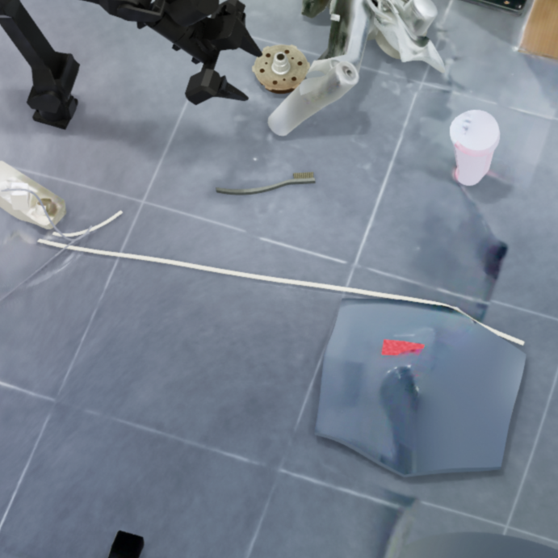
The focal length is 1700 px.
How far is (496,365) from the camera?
2.796 m

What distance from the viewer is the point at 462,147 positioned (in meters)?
2.843

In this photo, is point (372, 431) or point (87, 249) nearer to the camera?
point (372, 431)

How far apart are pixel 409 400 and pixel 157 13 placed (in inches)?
28.82

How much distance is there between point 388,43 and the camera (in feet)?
10.039

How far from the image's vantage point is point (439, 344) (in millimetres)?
2801

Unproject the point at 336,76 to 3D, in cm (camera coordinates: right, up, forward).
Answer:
(9.8, 34.7, 290.3)

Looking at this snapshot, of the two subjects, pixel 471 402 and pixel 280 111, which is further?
pixel 280 111

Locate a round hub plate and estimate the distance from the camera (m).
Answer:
[285,73], 3.068 m

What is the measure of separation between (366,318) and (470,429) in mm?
267

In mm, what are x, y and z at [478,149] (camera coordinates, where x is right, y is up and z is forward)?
(333, 216, 2840)

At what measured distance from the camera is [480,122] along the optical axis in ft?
9.390

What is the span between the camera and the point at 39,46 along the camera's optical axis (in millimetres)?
2877

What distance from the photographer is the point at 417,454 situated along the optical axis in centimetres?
272.0

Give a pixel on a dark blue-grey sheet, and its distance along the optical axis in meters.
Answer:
[437,395], 2.734 meters

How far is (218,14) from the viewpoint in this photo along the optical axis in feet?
8.940

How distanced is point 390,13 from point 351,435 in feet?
2.535

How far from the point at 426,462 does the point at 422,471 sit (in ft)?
0.051
